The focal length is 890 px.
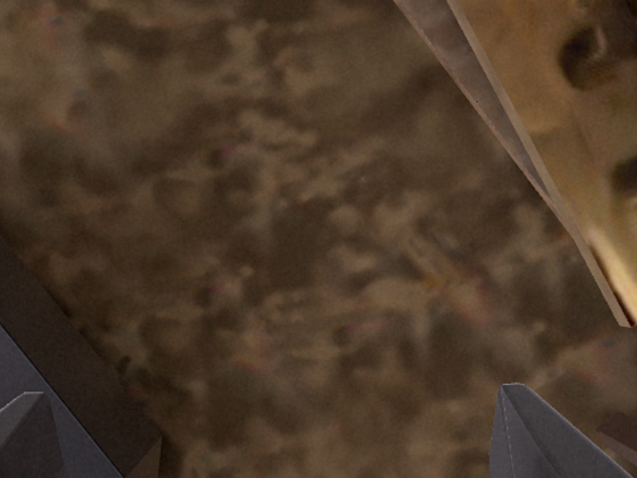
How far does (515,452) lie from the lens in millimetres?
97

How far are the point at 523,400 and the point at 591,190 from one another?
23.3cm

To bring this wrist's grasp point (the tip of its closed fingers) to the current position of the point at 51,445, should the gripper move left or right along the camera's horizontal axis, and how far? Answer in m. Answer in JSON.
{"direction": "left", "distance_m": 0.026}

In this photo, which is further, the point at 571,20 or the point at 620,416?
the point at 620,416

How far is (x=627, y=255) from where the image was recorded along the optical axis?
0.315m

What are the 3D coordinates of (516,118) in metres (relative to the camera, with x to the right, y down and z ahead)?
(0.071, -0.043, 0.320)

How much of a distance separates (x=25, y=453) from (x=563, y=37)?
0.269 meters

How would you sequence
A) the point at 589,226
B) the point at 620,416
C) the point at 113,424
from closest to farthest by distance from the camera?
the point at 589,226
the point at 113,424
the point at 620,416

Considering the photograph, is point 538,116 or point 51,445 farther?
point 538,116

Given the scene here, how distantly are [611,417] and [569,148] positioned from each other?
83.0 centimetres

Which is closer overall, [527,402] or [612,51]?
[527,402]

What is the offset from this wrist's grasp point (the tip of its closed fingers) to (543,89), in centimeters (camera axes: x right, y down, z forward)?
(8.5, -7.6, 20.9)

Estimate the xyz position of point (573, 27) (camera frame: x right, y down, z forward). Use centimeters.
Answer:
(9.1, -7.5, 31.8)

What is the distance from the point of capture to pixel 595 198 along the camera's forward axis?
31.6 centimetres

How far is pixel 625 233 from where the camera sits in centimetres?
31.5

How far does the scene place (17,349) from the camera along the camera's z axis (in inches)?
32.29

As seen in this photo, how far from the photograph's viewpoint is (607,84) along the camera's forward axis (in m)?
0.317

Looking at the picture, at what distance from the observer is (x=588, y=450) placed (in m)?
0.085

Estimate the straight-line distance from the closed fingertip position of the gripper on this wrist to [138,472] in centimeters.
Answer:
82.8

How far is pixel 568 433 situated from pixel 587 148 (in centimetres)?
24.3

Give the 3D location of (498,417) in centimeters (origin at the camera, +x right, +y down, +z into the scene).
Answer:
(2.1, 2.1, 10.5)

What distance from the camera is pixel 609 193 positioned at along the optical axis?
0.316 m

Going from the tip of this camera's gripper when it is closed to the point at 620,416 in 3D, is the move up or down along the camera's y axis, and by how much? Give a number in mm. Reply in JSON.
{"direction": "down", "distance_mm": 186}

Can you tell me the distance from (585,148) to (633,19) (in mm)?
49

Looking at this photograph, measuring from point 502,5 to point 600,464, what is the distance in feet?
0.853

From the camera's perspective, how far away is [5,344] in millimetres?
820

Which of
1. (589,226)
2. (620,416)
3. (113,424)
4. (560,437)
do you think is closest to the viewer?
(560,437)
